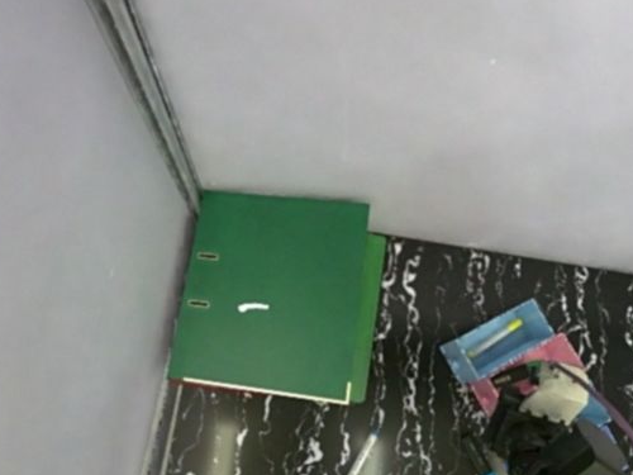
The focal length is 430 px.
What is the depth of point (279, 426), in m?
0.73
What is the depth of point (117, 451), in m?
0.59
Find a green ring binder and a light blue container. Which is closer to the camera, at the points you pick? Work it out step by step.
Green ring binder: at (310, 271), depth ≈ 67.6 cm
Light blue container: at (517, 343), depth ≈ 80.8 cm
Depths: 67.6 < 80.8
Closer: green ring binder
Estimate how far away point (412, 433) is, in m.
0.75
